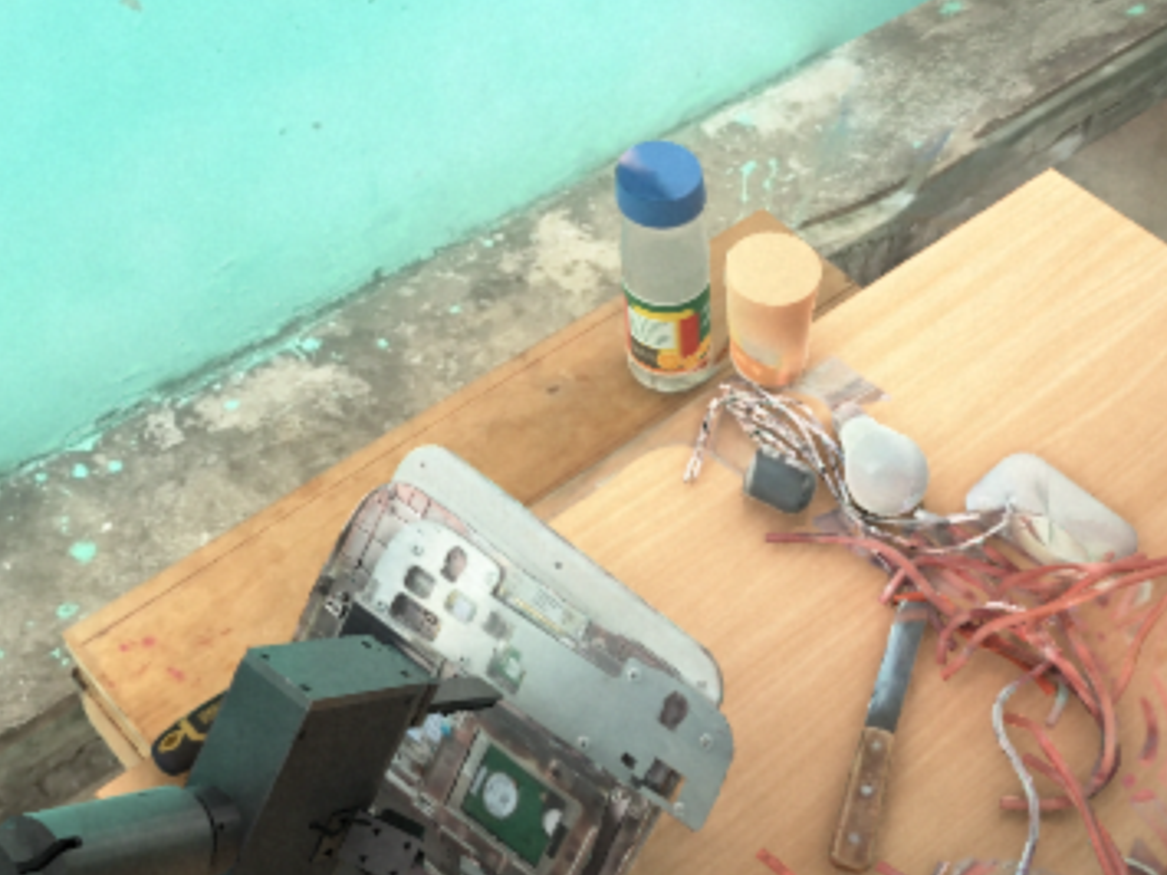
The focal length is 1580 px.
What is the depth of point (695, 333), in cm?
155.1
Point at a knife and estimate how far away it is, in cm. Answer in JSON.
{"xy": [912, 616], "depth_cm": 107.1}
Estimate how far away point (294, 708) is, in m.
0.686
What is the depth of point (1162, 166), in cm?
246.3
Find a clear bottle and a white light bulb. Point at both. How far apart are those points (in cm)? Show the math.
Clear bottle: pixel (682, 360), depth ≈ 157.4 cm
White light bulb: pixel (892, 462), depth ≈ 108.9 cm
Offset across the image ≈ 19.7 cm
Depth offset = 157.4 − 108.9 = 48.5 cm
Total distance = √(offset across the image² + depth offset²) = √(19.7² + 48.5²) = 52.3 cm
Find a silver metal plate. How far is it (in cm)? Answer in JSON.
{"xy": [570, 702], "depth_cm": 86.5}
